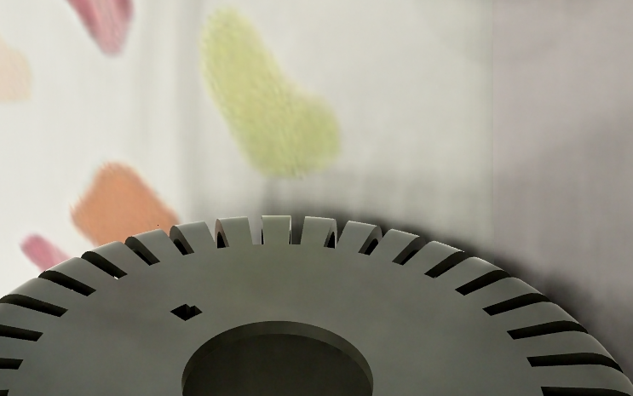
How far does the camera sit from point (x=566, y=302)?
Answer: 0.118 metres.
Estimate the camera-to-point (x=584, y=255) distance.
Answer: Estimated at 0.112 metres.
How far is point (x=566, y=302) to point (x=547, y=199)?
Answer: The distance is about 0.017 metres.
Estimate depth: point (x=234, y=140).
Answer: It's roughly 0.133 metres from the lens.
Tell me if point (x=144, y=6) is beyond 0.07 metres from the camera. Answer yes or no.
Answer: Yes.
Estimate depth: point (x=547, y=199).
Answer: That's 0.111 metres.
